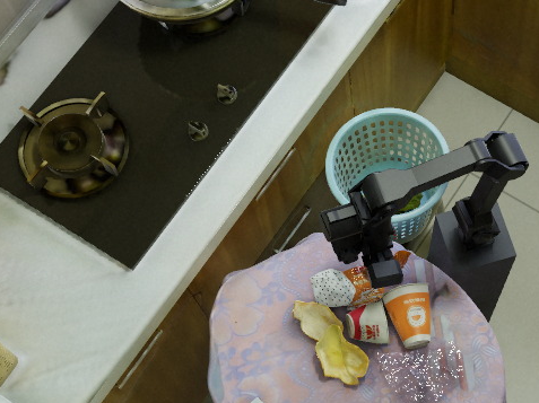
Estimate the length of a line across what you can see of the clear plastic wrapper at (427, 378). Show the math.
Real size ~ 15.4 cm
Endpoints: (390, 385), (463, 372)
Size in the image = sqrt((463 - 390)**2 + (385 - 372)**2) = 74 px
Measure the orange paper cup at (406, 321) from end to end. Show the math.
Real size ~ 13.4 cm
Endpoints: (405, 284), (408, 348)
Size in the image = sqrt((408 - 405)**2 + (348 - 284)**2) = 64 px
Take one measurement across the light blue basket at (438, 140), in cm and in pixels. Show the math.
Real size ~ 26.7 cm
Endpoints: (325, 173), (428, 120)
Size in the image = sqrt((428 - 325)**2 + (173 - 120)**2) = 116 px
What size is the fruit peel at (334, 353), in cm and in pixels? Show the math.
Real size ~ 11.4 cm
Endpoints: (320, 338), (358, 378)
Size in the image = sqrt((358 - 320)**2 + (378 - 338)**2) = 55 px
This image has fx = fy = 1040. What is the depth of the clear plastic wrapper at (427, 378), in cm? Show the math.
Depth = focal length * real size / size in the image = 1040 * 15.4 / 74 = 216.4 cm
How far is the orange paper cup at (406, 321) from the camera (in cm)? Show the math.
Depth = focal length * real size / size in the image = 1040 * 13.4 / 64 = 217.8 cm
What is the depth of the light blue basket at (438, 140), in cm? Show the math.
Depth = focal length * real size / size in the image = 1040 * 26.7 / 116 = 239.4 cm
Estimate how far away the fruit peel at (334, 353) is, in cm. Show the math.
Depth = focal length * real size / size in the image = 1040 * 11.4 / 55 = 215.6 cm
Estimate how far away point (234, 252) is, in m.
2.35
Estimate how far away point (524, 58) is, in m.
2.84
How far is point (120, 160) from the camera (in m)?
2.15
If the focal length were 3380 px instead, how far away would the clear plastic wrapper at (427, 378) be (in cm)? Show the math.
Depth = focal length * real size / size in the image = 3380 * 15.4 / 74 = 703.4 cm
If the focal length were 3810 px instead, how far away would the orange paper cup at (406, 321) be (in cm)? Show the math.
Depth = focal length * real size / size in the image = 3810 * 13.4 / 64 = 797.7 cm
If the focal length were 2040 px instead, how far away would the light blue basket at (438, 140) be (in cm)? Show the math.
Depth = focal length * real size / size in the image = 2040 * 26.7 / 116 = 469.6 cm
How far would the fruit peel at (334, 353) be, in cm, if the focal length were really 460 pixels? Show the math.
Depth = focal length * real size / size in the image = 460 * 11.4 / 55 = 95.3 cm
